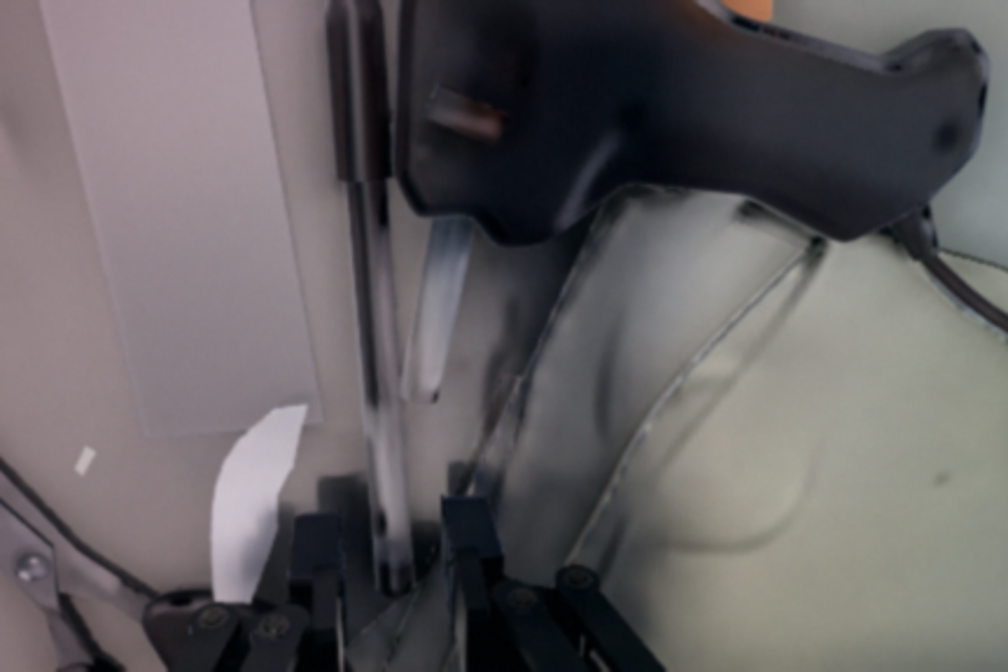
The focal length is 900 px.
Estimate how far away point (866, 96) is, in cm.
16.1
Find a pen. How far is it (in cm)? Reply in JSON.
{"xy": [362, 103], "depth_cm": 15.6}
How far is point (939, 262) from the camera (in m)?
0.175
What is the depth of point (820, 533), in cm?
19.3
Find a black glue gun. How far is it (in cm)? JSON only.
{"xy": [498, 108], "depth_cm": 15.3}
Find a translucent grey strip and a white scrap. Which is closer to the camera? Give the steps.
Translucent grey strip: pixel (190, 171), depth ≈ 16.2 cm
White scrap: pixel (243, 500), depth ≈ 18.2 cm
Comparison: 16.2 < 18.2
Answer: translucent grey strip
